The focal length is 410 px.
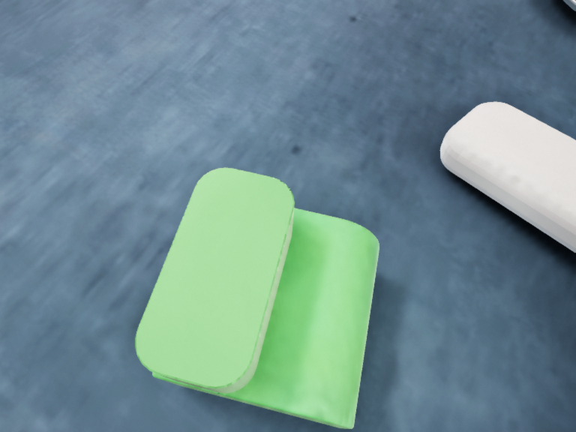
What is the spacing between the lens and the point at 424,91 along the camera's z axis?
218 millimetres

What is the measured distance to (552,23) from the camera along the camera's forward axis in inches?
9.60

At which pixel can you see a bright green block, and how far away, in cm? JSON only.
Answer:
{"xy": [262, 278], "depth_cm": 11.0}

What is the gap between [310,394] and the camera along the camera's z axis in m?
0.116

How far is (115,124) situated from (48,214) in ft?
0.177

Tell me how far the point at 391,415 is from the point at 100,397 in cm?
10.5

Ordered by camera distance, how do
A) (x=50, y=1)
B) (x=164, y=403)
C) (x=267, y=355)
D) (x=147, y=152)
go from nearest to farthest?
(x=267, y=355)
(x=164, y=403)
(x=147, y=152)
(x=50, y=1)

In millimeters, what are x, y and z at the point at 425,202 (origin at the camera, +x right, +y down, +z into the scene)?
(63, -6, 188)

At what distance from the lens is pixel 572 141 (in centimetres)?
17.5

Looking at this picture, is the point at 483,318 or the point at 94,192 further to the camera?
the point at 94,192

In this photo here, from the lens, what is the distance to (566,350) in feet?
0.525

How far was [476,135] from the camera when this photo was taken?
18.0 cm

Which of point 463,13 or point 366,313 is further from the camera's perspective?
point 463,13

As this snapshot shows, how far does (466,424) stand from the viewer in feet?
0.484

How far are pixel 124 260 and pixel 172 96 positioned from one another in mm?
90

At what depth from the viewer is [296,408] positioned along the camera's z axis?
4.50 inches

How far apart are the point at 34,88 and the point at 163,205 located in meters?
0.102

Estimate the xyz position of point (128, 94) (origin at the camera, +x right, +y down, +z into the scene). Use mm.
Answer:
(-82, -63, 212)
